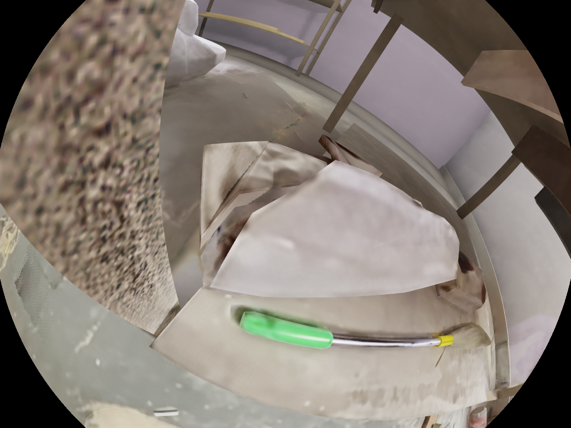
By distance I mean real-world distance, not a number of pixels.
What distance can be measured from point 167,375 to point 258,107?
0.969m

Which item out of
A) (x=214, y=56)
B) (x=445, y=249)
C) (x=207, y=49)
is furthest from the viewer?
(x=214, y=56)

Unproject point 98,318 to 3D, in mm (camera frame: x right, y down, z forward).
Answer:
(-295, 164, 189)

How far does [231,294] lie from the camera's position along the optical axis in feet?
0.508

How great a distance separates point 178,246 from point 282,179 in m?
0.289

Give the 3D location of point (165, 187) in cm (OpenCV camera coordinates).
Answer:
(-26.6, -6.0, 39.2)

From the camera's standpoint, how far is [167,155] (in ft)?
1.466

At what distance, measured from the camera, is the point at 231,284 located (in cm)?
10.1

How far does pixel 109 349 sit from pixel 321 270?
34.1 centimetres

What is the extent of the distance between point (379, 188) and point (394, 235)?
30mm

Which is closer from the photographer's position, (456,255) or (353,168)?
(353,168)

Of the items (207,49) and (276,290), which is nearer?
(276,290)

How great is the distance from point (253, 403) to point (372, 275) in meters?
0.299

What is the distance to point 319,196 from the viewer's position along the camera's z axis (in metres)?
0.107

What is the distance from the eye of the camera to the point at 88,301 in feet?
0.634

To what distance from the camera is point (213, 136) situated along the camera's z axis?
1.861 feet

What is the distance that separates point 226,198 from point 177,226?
302 millimetres

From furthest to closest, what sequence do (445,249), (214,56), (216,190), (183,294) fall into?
1. (214,56)
2. (183,294)
3. (445,249)
4. (216,190)

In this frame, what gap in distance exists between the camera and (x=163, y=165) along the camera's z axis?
424mm

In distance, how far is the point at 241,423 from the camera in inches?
7.24

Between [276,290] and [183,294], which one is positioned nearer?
[276,290]

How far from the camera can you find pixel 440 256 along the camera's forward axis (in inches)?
4.97

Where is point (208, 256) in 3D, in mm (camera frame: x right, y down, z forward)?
(-62, 34, 153)
